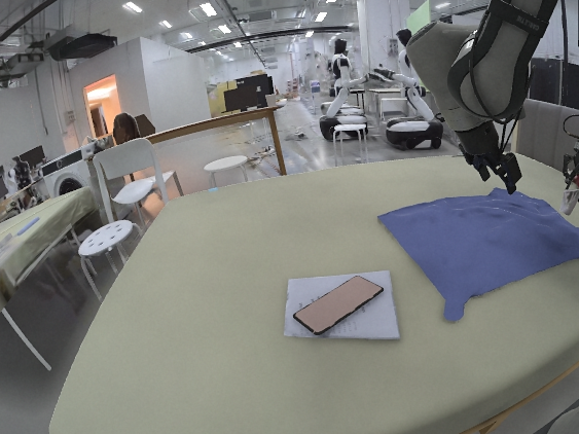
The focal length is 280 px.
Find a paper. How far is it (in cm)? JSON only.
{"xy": [375, 326], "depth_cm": 47.0}
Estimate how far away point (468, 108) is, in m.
0.30
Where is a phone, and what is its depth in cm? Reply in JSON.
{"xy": [336, 298], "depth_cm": 53.3}
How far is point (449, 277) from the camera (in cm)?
56.5
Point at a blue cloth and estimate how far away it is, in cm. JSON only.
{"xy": [455, 262], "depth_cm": 59.7}
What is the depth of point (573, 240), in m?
0.62
